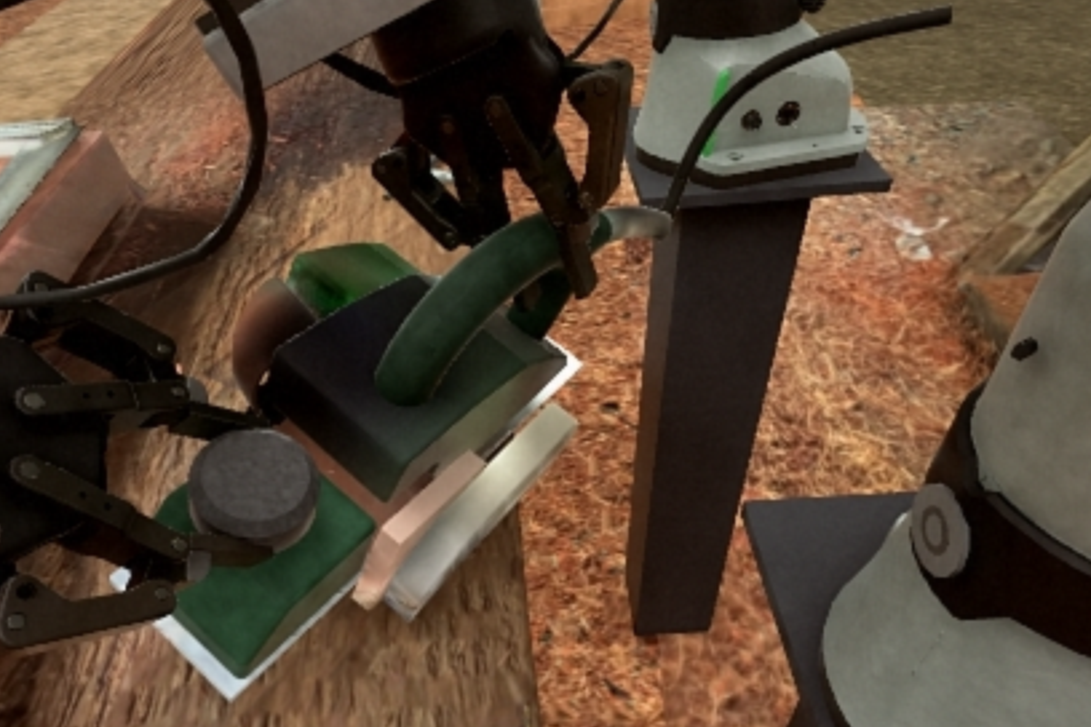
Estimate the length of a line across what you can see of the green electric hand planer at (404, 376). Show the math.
Real span ~ 27.5 cm
Edges: (167, 638), (548, 219)
Apparent span = sqrt((548 - 167)**2 + (638 - 219)**2) = 566 px
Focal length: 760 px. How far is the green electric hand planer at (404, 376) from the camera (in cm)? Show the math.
Depth = focal length * real span / apparent span = 760 * 27.5 / 566 = 36.9 cm
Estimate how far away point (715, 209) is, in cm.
78.0
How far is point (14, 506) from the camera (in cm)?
25.2
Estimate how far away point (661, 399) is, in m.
0.959
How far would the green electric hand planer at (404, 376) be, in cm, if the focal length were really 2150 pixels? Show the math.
Depth = focal length * real span / apparent span = 2150 * 27.5 / 566 = 104.5 cm
